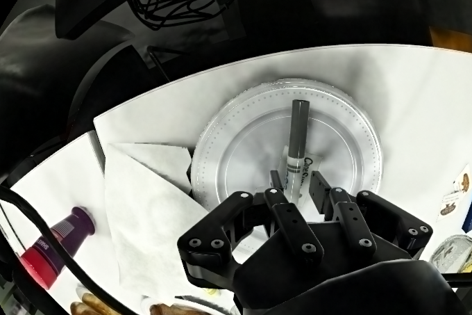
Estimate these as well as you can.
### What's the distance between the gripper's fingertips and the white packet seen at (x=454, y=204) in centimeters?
It's 29.1 cm.

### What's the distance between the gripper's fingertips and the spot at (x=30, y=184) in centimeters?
It's 42.9 cm.

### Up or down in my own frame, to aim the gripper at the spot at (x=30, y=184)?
Shift down.

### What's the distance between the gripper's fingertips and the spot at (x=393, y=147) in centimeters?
It's 11.7 cm.

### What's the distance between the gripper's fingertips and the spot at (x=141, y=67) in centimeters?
It's 42.5 cm.

